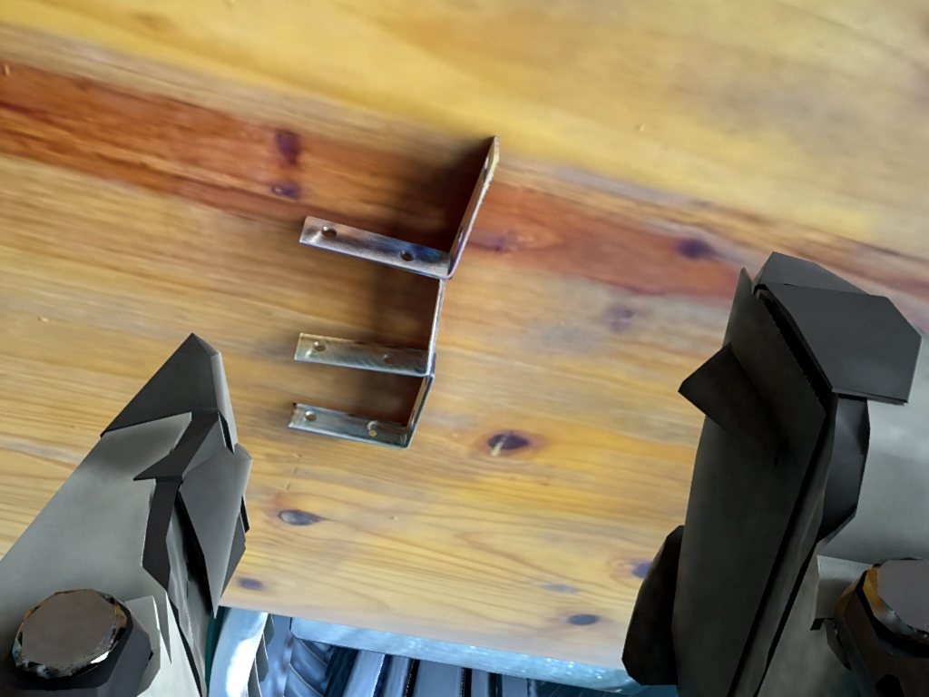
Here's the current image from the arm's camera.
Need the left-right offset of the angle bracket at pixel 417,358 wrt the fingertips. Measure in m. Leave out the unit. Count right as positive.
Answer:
-0.021
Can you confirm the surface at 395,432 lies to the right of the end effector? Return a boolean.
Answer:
false
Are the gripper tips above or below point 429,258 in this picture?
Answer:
below
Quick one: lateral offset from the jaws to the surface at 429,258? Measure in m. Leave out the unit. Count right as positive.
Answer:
-0.014
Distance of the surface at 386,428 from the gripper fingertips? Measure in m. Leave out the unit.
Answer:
0.314
